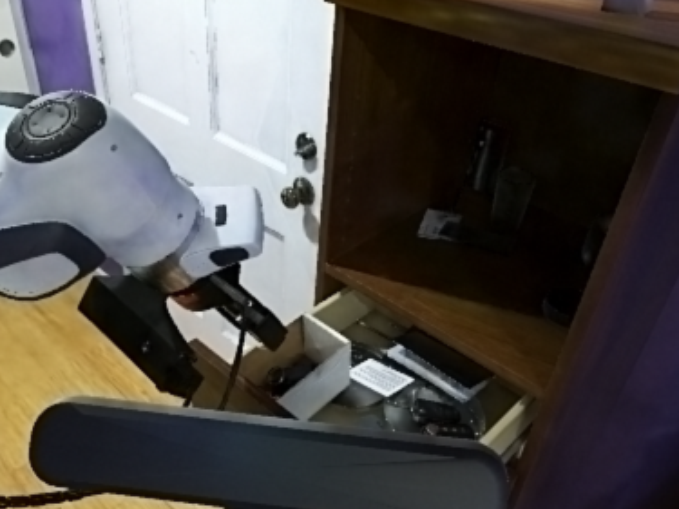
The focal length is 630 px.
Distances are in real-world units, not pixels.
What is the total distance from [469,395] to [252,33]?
0.980 metres

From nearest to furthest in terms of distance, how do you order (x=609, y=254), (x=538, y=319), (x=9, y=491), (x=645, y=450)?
(x=609, y=254), (x=538, y=319), (x=645, y=450), (x=9, y=491)

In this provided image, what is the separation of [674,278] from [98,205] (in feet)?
2.705

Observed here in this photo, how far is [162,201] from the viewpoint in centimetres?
46.9

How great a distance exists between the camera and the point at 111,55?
6.046 ft

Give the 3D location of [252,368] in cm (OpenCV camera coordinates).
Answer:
(-11.5, 14.9, 80.3)

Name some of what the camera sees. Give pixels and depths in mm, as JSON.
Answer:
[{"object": "small glass", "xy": [515, 203], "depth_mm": 961}]

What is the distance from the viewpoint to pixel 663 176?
595mm

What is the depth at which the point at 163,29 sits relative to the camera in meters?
1.644

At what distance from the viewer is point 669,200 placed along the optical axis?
66.1 cm

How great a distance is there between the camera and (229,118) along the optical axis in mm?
1599

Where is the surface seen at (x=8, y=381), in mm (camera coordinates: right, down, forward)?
(-1158, 444, 2089)

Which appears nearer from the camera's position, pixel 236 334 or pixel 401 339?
pixel 401 339

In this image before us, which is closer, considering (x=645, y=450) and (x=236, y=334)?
(x=645, y=450)

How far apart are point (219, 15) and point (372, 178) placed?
80.7 centimetres

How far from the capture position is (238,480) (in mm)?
205

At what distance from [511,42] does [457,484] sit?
1.512 feet

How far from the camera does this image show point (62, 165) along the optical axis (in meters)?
0.406
